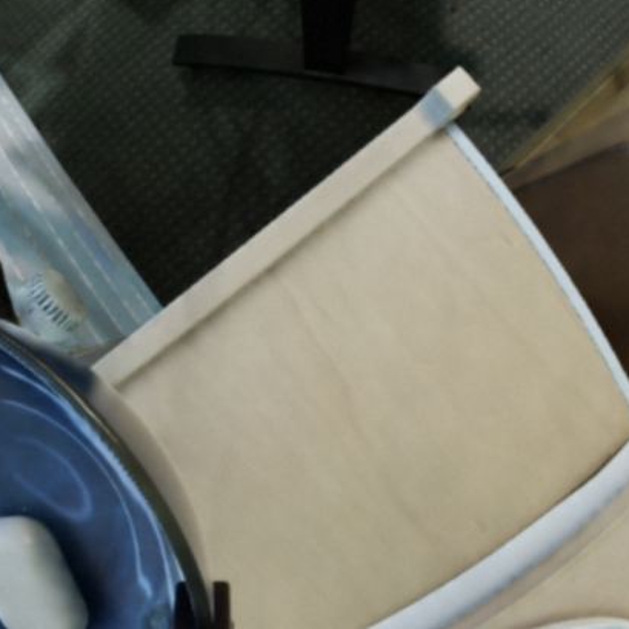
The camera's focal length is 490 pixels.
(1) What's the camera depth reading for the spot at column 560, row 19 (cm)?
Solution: 93.4 cm
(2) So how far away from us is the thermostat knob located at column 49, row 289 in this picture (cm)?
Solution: 37.2 cm
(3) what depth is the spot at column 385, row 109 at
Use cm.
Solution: 94.6 cm
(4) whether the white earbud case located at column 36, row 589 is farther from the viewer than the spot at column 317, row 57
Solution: No
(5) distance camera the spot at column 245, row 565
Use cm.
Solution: 28.0 cm
